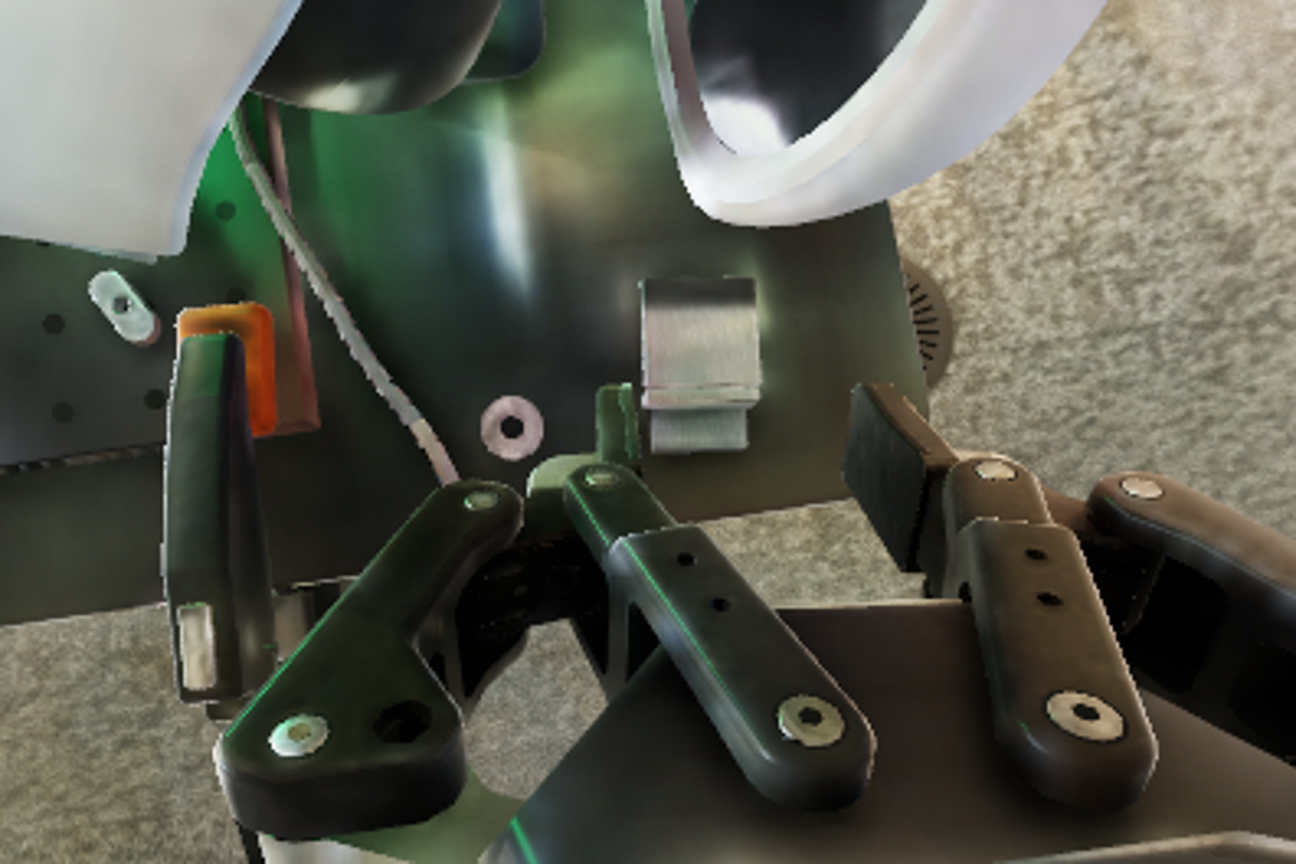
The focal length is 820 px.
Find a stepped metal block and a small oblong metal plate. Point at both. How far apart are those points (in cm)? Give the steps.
Stepped metal block: pixel (695, 371), depth: about 22.4 cm
Small oblong metal plate: pixel (142, 325), depth: about 22.2 cm
Gap in the image plane: about 15.1 cm
Depth gap = 22.4 - 22.2 = 0.2 cm
Distance = sqrt(gap in the image plane^2 + depth gap^2) = sqrt(15.1^2 + 0.2^2) = 15.1 cm
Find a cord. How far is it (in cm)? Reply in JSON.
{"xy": [436, 456], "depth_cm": 21.3}
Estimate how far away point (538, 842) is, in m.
0.071
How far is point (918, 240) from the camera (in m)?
1.096
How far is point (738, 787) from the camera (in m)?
0.075
